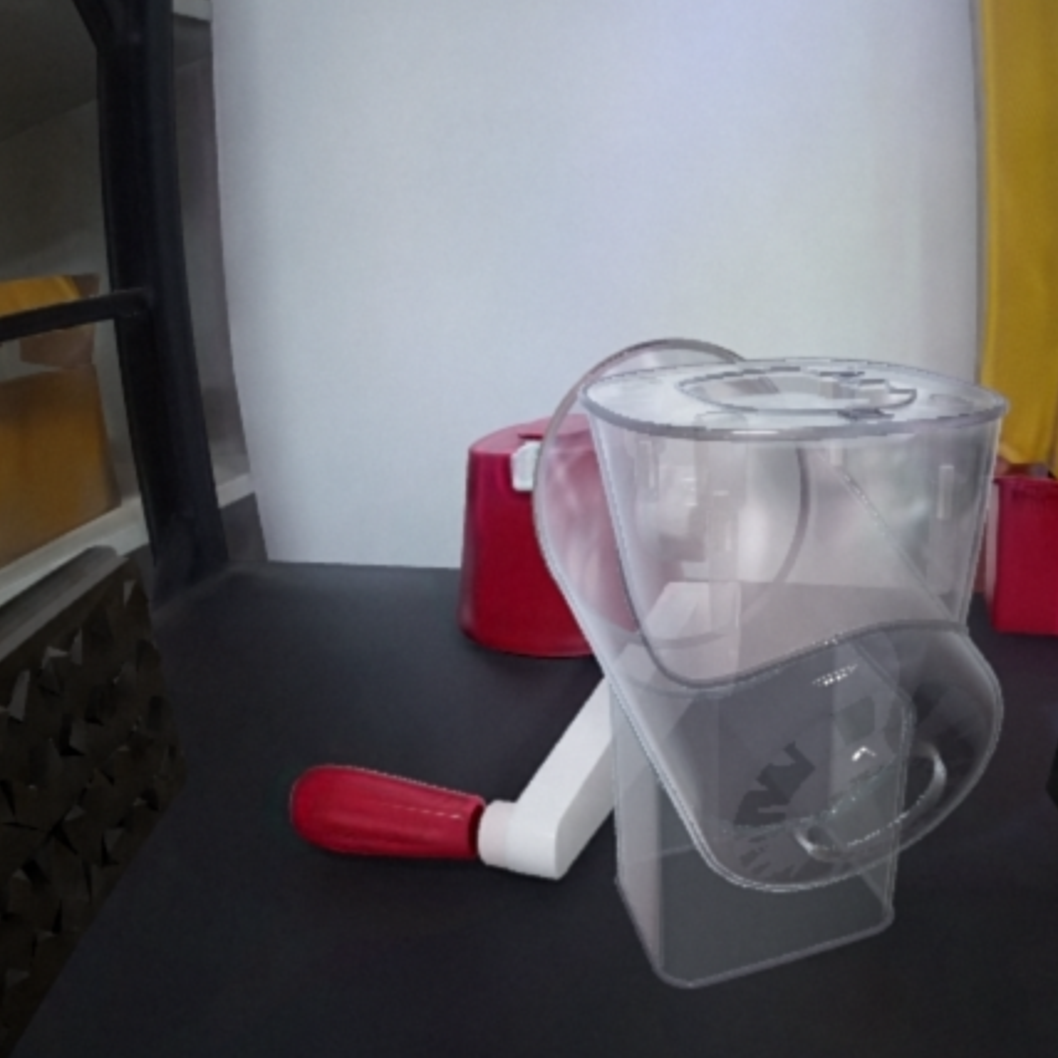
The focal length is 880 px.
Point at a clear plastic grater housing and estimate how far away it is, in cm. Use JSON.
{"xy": [796, 595], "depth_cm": 14.2}
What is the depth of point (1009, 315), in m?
0.39
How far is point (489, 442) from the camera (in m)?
0.39
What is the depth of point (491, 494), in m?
0.37
